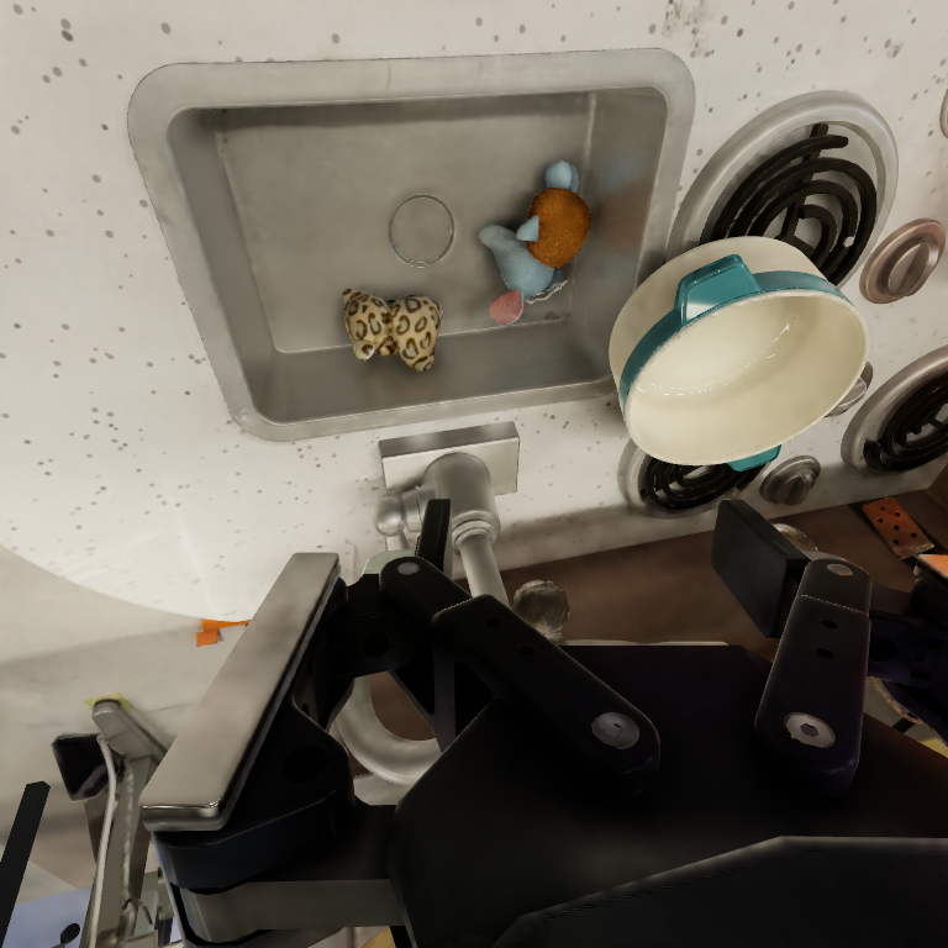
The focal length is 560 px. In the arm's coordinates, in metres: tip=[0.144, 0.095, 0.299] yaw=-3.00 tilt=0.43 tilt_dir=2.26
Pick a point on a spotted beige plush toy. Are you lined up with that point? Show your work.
Spotted beige plush toy: pixel (367, 312)
Going straight down, the gripper lands at: (436, 236)
Error right in the image ≈ -0.050 m
Error up in the image ≈ -0.032 m
Image right, in the arm's axes = (cos(yaw), sin(yaw)) = (cos(-3.00), sin(-3.00)) = (-0.990, -0.141)
Image up, in the arm's axes = (-sin(yaw), cos(yaw)) = (0.141, -0.990)
Move = error right × image right + error up × image up = -0.050 × (-0.990, -0.141) + (-0.032) × (0.141, -0.990) = (0.045, 0.039) m
Goal = tip + move = (0.144, 0.095) + (0.045, 0.039) = (0.189, 0.134) m
Length of the move = √(0.045² + 0.039²) = 0.060 m
Lined up (within 0.02 m)? 0.060 ≥ 0.02, so no
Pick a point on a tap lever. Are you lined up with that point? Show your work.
Tap lever: pixel (390, 520)
Going straight down, the gripper lands at: (436, 236)
Error right in the image ≈ -0.056 m
Error up in the image ≈ -0.120 m
Image right, in the arm's axes = (cos(yaw), sin(yaw)) = (cos(-3.00), sin(-3.00)) = (-0.990, -0.141)
Image up, in the arm's axes = (-sin(yaw), cos(yaw)) = (0.141, -0.990)
Move = error right × image right + error up × image up = -0.056 × (-0.990, -0.141) + (-0.120) × (0.141, -0.990) = (0.039, 0.127) m
Goal = tip + move = (0.144, 0.095) + (0.039, 0.127) = (0.183, 0.222) m
Length of the move = √(0.039² + 0.127²) = 0.133 m
Lined up (within 0.02 m)? 0.133 ≥ 0.02, so no
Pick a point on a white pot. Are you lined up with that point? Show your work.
White pot: pixel (741, 345)
Going straight down, the gripper lands at: (436, 236)
Error right in the image ≈ 0.174 m
Error up in the image ≈ -0.050 m
Image right, in the arm's axes = (cos(yaw), sin(yaw)) = (cos(-3.00), sin(-3.00)) = (-0.990, -0.141)
Image up, in the arm's axes = (-sin(yaw), cos(yaw)) = (0.141, -0.990)
Move = error right × image right + error up × image up = 0.174 × (-0.990, -0.141) + (-0.050) × (0.141, -0.990) = (-0.179, 0.025) m
Goal = tip + move = (0.144, 0.095) + (-0.179, 0.025) = (-0.035, 0.120) m
Length of the move = √((-0.179)² + 0.025²) = 0.181 m
Lined up (within 0.02 m)? 0.181 ≥ 0.02, so no
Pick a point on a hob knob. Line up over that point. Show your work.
Hob knob: pixel (901, 277)
Going straight down, the gripper lands at: (436, 236)
Error right in the image ≈ 0.283 m
Error up in the image ≈ -0.022 m
Image right, in the arm's axes = (cos(yaw), sin(yaw)) = (cos(-3.00), sin(-3.00)) = (-0.990, -0.141)
Image up, in the arm's axes = (-sin(yaw), cos(yaw)) = (0.141, -0.990)
Move = error right × image right + error up × image up = 0.283 × (-0.990, -0.141) + (-0.022) × (0.141, -0.990) = (-0.283, -0.018) m
Goal = tip + move = (0.144, 0.095) + (-0.283, -0.018) = (-0.139, 0.077) m
Length of the move = √((-0.283)² + (-0.018)²) = 0.284 m
Lined up before the move (within 0.02 m)? 0.284 ≥ 0.02, so no
